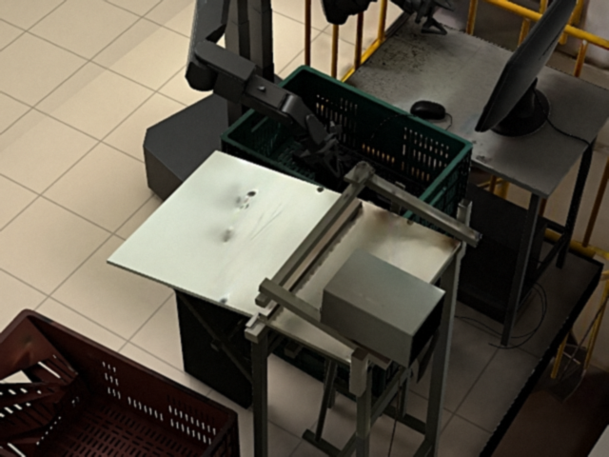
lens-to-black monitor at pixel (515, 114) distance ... 3.6 m
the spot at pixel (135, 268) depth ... 3.0 m
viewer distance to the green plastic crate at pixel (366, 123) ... 3.6 m
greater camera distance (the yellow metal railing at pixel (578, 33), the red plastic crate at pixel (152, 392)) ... the yellow metal railing
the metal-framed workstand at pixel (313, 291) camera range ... 2.9 m
